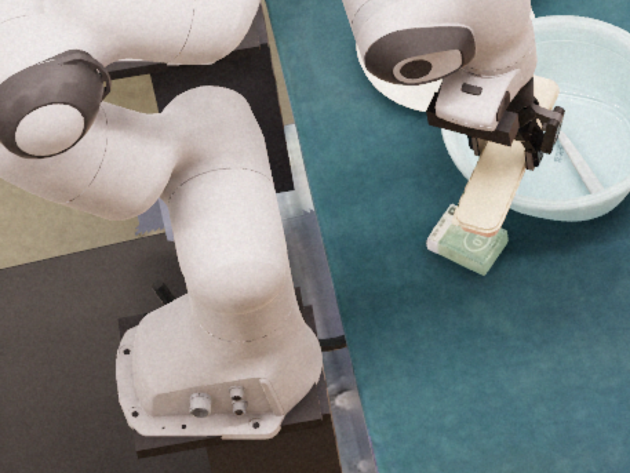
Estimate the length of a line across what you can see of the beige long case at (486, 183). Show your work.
True size: about 5.2 cm
Opposite edges: (470, 176), (514, 195)
Apparent size = sqrt((514 - 470)^2 + (195 - 176)^2) = 48 px
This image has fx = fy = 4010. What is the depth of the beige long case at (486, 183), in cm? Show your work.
Depth = focal length * true size / apparent size = 4010 * 5.2 / 48 = 434.4 cm
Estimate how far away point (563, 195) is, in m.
4.469
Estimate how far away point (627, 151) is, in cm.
449.7
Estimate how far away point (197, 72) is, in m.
4.636
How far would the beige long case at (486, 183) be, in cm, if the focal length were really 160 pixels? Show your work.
Depth = focal length * true size / apparent size = 160 * 5.2 / 48 = 17.3 cm
